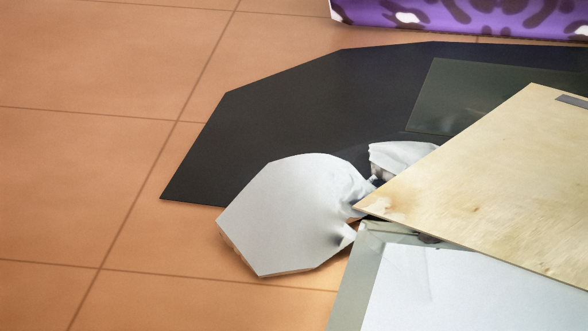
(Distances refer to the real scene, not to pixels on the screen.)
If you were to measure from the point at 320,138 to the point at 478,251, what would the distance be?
40.5 centimetres

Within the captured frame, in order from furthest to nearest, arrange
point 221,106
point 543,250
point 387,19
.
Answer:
point 387,19 → point 221,106 → point 543,250

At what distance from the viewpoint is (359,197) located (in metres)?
2.185

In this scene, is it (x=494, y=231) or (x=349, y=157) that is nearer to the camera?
(x=494, y=231)

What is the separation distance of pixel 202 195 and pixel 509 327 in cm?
51.6

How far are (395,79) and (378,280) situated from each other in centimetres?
62.8

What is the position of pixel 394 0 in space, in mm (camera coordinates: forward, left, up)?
(2688, -165, 270)

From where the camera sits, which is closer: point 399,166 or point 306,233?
point 306,233

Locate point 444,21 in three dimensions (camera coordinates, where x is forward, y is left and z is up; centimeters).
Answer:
(268.6, -24.7, 23.5)

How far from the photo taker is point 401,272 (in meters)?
1.999

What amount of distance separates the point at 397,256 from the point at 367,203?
0.134 metres

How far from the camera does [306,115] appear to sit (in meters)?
2.433

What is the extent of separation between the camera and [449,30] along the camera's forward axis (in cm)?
269.0

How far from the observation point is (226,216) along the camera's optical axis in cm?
211.4

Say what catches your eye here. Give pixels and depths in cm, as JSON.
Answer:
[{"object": "silver metal ruler", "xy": [565, 97], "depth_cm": 245.9}, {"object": "light plywood board", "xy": [502, 187], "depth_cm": 218.9}]

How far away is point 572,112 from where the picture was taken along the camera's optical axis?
2.413 meters

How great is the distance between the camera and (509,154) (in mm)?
2276

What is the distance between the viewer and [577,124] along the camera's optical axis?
93.45 inches
